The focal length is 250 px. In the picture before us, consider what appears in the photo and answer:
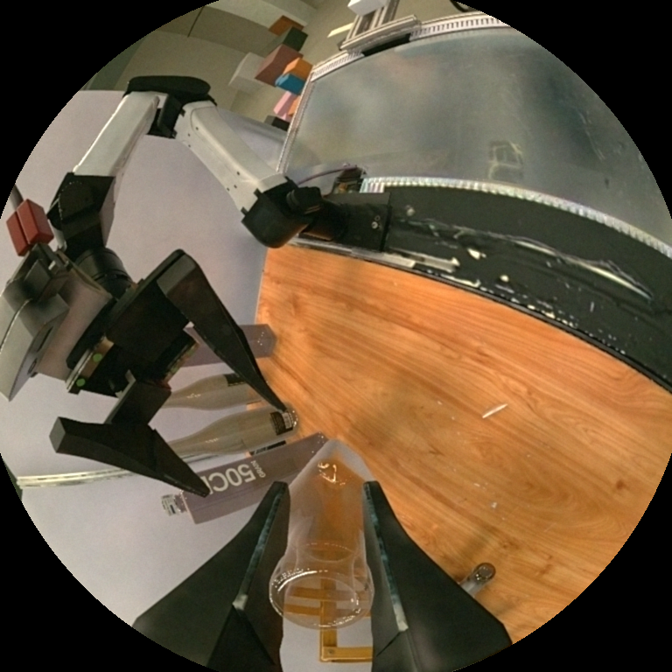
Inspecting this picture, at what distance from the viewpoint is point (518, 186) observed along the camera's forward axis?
0.183 m

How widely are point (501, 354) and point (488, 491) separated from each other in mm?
178

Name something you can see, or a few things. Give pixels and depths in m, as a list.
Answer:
- dark wine bottle [483, 570]: 0.152 m
- clear wine bottle [273, 428]: 0.447 m

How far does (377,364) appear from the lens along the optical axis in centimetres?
34.7

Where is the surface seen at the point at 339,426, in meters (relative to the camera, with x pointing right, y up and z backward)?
(0.005, -0.159, -0.412)

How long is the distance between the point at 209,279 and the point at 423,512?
660 millimetres

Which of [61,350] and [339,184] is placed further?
[339,184]

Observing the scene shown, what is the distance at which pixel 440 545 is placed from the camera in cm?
26.4

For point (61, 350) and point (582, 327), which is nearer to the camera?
point (61, 350)

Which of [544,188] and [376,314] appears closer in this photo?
[544,188]

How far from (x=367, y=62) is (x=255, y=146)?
0.341 m

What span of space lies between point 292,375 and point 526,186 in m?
0.507

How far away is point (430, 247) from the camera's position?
27.4cm

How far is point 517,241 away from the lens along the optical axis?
19.8 cm

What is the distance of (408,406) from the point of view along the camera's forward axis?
31.3 centimetres

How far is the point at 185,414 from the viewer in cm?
62.6

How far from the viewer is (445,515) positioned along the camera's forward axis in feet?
0.869

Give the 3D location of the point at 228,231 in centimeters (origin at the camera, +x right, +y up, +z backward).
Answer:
(-26.4, 25.8, -52.8)
